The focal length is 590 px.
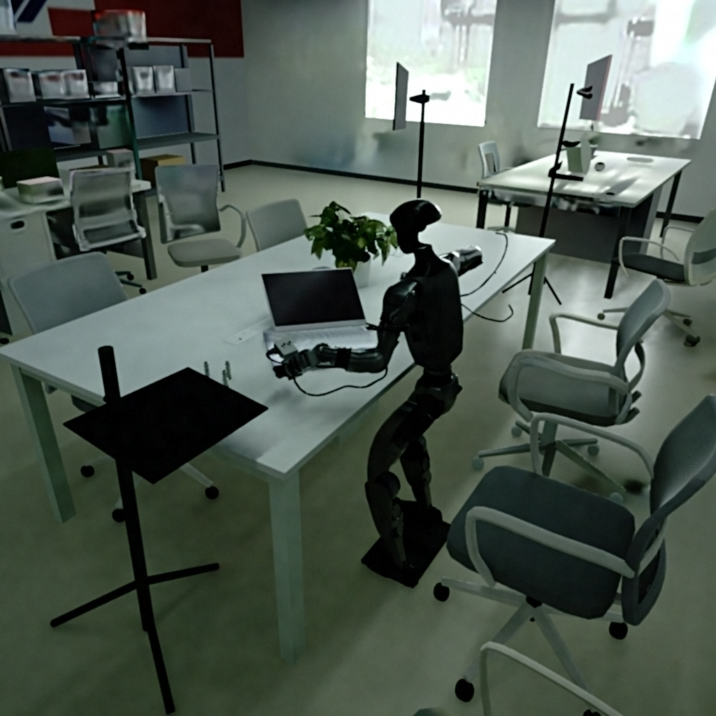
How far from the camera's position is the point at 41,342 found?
6.653 feet

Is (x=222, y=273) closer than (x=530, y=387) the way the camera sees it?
No

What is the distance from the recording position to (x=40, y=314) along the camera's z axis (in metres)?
2.247

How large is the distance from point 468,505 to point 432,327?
0.528 metres

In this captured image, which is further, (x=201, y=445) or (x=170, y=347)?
(x=170, y=347)

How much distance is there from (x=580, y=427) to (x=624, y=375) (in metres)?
0.812

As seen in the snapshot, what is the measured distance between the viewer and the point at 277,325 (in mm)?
2087

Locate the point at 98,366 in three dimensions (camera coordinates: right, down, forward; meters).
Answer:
(-0.823, 0.028, 1.878)

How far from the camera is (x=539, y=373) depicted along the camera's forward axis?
2.407 meters

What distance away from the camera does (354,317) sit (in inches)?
84.86

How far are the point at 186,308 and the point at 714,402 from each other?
1.793 m

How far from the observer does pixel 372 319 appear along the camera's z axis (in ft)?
7.347

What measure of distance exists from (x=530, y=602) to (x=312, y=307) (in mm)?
1199

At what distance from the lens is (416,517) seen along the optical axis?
7.598 ft

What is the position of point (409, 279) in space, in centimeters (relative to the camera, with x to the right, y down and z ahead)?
(14.3, -21.9, 164.4)

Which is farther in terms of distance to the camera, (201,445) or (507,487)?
(507,487)

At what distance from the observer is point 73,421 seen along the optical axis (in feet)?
4.364

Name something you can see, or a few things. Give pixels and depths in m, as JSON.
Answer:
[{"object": "green potted plant", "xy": [345, 234], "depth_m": 2.352}, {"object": "chair", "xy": [514, 533], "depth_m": 1.610}]
